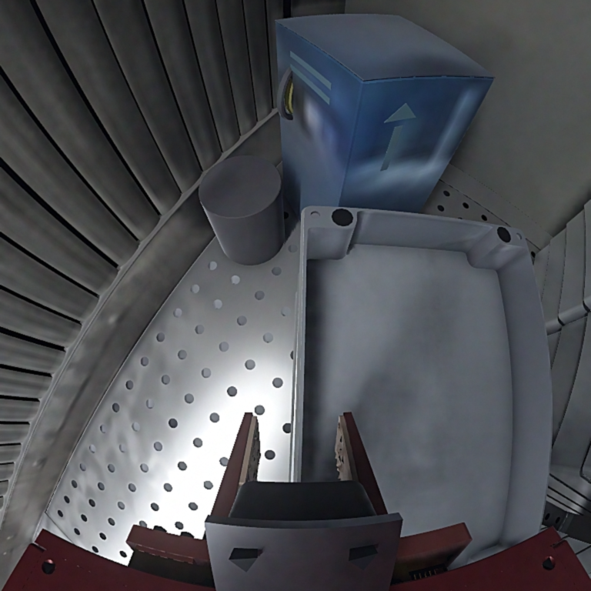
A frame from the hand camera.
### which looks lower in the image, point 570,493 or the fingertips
In the image, point 570,493 appears lower than the fingertips.

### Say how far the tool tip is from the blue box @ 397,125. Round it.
Estimated at 19 centimetres.

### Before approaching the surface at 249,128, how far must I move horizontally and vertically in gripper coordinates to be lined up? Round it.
Move the gripper 5 centimetres to the left and 20 centimetres up.

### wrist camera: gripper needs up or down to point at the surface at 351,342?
Up, in its own frame.

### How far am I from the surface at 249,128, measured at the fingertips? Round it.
Something like 31 centimetres.

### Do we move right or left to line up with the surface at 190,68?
Left, that's it.

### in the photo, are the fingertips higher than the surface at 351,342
No.

